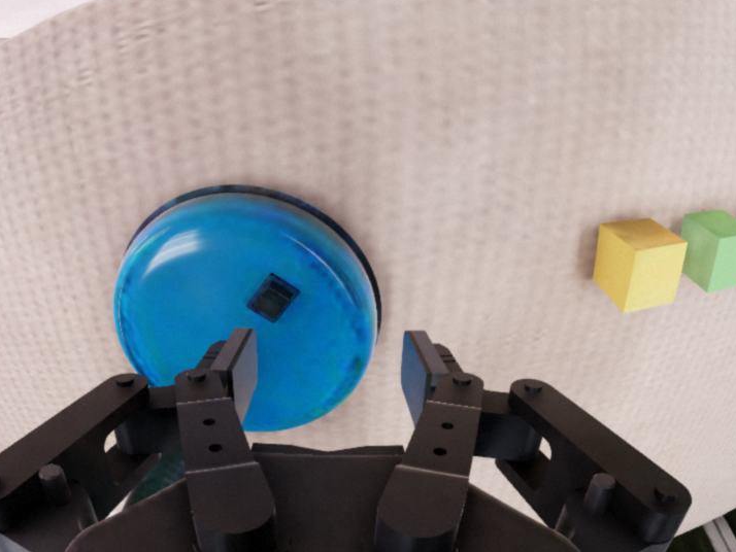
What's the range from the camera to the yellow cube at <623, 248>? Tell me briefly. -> It's 7.6 in away.
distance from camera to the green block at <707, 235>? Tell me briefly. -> It's 7.6 in away.
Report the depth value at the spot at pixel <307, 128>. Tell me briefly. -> It's 7.2 in away.
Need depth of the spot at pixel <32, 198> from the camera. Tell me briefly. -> Roughly 7.3 in from the viewpoint.
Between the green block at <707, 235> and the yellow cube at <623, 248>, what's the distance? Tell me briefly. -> The distance is about 2.5 in.
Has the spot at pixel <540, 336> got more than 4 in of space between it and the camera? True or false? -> true
